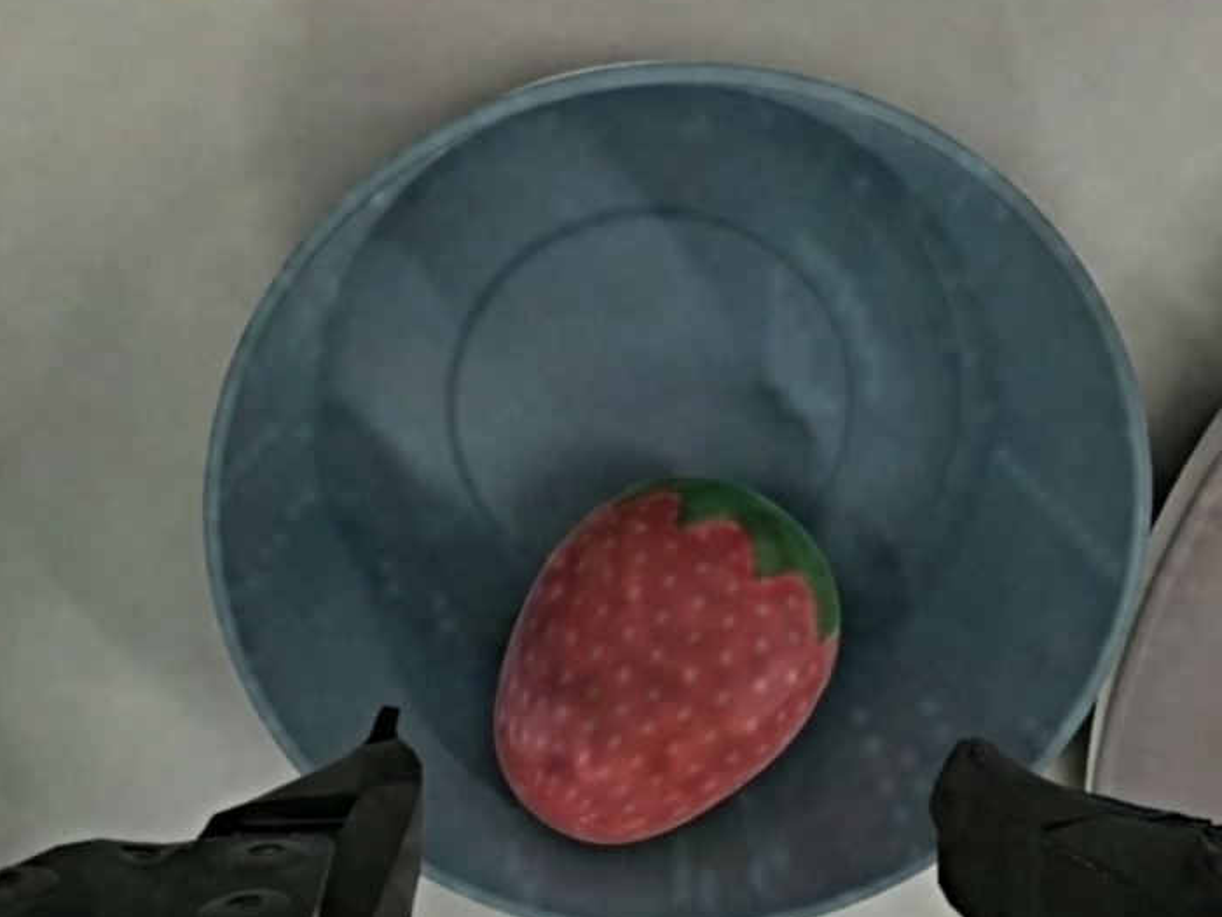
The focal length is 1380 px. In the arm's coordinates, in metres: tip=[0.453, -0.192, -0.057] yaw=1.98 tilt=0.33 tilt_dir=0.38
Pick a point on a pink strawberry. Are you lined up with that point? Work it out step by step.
Pink strawberry: pixel (671, 648)
Spot straight below the gripper: (660, 687)
Offset right in the picture ≈ 0.001 m
Offset up in the picture ≈ 0.004 m
Picture right, in the arm's axes = (cos(yaw), sin(yaw)) = (cos(1.98), sin(1.98)) = (-0.398, 0.917)
Picture up, in the arm's axes = (-sin(yaw), cos(yaw)) = (-0.917, -0.398)
Move = offset right * picture right + offset up * picture up = 0.001 * (-0.398, 0.917) + 0.004 * (-0.917, -0.398) = (-0.004, -0.001) m
New position = tip + move = (0.453, -0.192) + (-0.004, -0.001) = (0.449, -0.193) m
Length of the move = sqrt((-0.004)^2 + (-0.001)^2) = 0.004 m
Lined up (within 0.02 m)? 0.004 < 0.02, so yes
